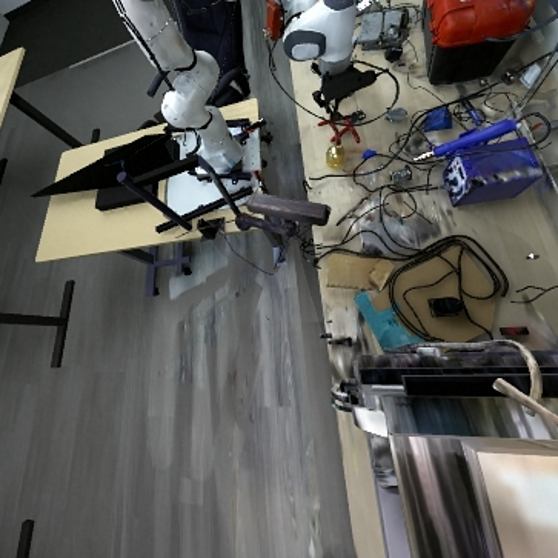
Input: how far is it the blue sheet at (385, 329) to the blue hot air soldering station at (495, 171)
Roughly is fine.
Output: As the crow flies, the blue sheet at (385, 329) to the blue hot air soldering station at (495, 171) is 51cm.
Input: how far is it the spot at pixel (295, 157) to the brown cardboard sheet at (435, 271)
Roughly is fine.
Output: As the crow flies, the spot at pixel (295, 157) to the brown cardboard sheet at (435, 271) is 150cm.
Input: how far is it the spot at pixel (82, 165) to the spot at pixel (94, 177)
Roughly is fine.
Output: As the crow flies, the spot at pixel (82, 165) to the spot at pixel (94, 177) is 26cm.
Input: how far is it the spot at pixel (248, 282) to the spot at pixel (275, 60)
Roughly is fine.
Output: As the crow flies, the spot at pixel (248, 282) to the spot at pixel (275, 60) is 202cm.
